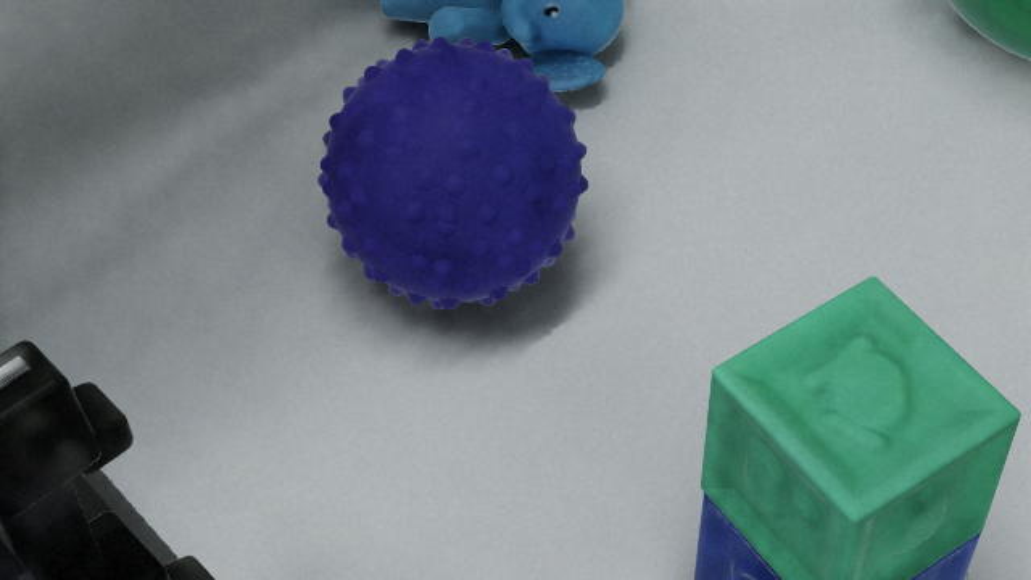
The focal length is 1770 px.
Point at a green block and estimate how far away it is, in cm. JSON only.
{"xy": [915, 464], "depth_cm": 41.6}
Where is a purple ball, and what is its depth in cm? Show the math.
Pixel: (484, 157)
Endpoints: (340, 232), (573, 111)
Size in the image = √((573 − 340)² + (232 − 111)²) = 263 px
True size ≈ 8.2 cm
Distance = focal length × true size / size in the image = 1770 × 8.2 / 263 = 55.2 cm
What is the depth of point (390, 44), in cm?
66.9
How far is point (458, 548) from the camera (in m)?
0.53
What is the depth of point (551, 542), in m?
0.53
